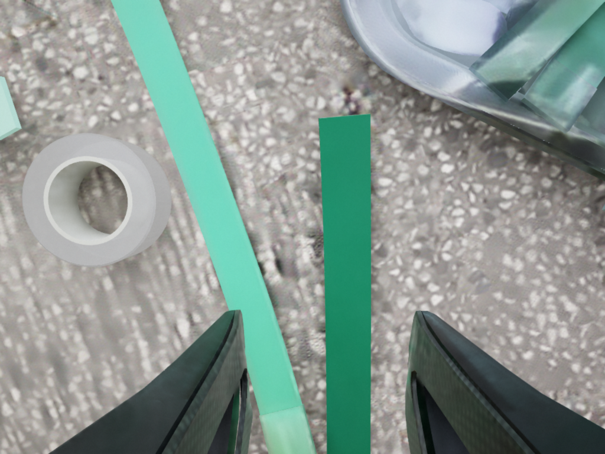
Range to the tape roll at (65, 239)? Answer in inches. 5 inches
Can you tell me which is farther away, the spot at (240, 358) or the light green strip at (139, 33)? the light green strip at (139, 33)
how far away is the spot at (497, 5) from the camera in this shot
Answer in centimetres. 14 centimetres
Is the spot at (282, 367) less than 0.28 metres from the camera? yes
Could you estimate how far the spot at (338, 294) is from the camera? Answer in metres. 0.15 metres
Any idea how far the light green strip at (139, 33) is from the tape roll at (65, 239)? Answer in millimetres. 72 millimetres
